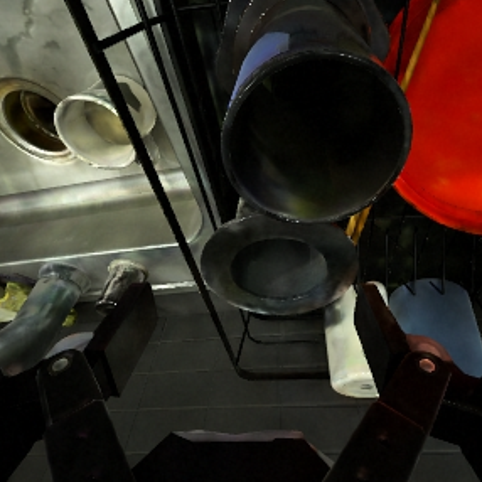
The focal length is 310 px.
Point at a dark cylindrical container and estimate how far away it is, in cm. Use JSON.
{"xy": [297, 150], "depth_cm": 16.6}
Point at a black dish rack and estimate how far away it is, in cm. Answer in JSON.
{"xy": [101, 69], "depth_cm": 13.3}
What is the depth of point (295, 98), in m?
0.24
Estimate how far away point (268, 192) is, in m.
0.13
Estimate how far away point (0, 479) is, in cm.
7.9
